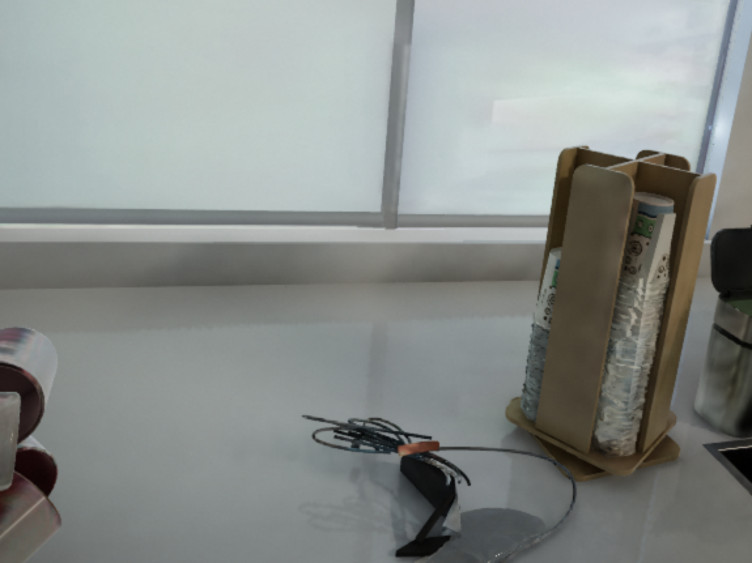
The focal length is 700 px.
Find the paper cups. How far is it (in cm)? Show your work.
Position in the image: (616, 417)
Edge pixels: (610, 329), (656, 338)
Apparent size = √((656 - 610)² + (338 - 329)²) = 47 px
Physical size ≈ 6.9 cm
Depth = focal length · physical size / apparent size = 700 · 6.9 / 47 = 102.8 cm
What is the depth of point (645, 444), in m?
1.06
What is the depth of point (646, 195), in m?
1.01
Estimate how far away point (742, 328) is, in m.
1.16
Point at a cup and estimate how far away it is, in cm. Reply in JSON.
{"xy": [644, 208], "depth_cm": 96.1}
